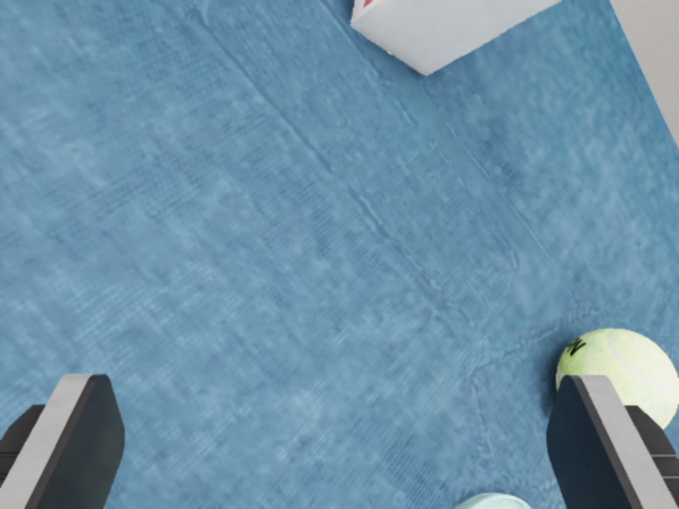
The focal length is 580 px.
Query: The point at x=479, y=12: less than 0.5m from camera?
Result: Yes
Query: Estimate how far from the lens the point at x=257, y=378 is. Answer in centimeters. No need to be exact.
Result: 25cm
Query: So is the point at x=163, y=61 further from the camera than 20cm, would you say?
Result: Yes
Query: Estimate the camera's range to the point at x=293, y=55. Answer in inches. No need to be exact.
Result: 11in
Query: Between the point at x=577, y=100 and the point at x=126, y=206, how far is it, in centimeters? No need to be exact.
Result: 34cm
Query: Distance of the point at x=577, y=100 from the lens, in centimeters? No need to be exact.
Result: 43cm
